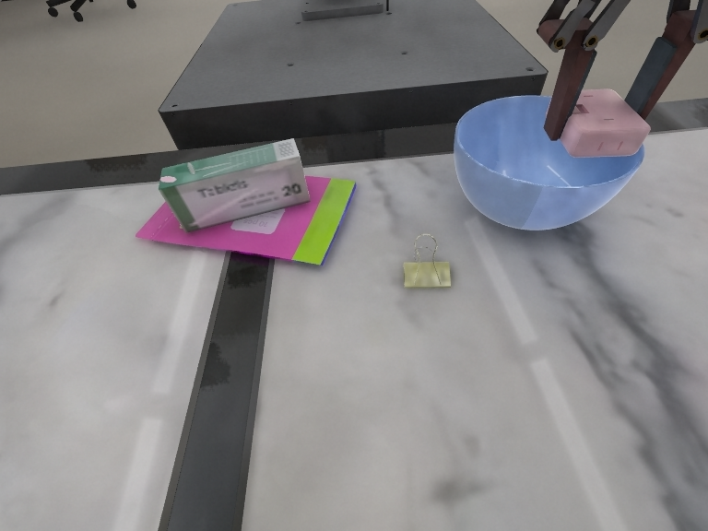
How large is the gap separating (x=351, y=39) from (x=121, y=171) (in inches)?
17.75

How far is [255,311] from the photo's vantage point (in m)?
0.296

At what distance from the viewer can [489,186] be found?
280 millimetres

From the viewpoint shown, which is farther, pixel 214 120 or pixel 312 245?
pixel 214 120

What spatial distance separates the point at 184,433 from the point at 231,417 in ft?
0.105

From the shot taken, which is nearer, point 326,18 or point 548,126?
point 548,126

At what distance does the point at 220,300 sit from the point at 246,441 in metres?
0.123

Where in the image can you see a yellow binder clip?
(427, 277)

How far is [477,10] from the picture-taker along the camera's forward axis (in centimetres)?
67.7

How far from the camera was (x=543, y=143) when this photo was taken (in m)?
0.362

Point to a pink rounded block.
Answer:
[617, 134]

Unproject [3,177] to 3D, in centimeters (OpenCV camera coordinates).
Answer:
(-47.1, -11.8, 46.5)

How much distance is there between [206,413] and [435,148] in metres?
0.374

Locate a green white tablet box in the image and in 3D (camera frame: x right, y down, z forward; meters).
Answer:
[202, 198], at (-0.144, -0.064, 0.330)

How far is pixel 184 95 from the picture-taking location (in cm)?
52.4

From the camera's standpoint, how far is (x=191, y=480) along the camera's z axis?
21.7 cm

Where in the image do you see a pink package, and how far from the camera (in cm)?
(317, 221), 34.8 cm

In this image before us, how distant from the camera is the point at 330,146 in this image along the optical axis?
0.454 m

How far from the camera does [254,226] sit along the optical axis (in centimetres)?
34.9

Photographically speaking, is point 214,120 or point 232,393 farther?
point 214,120

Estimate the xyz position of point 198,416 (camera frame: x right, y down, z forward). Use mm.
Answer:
(-109, 106, 242)
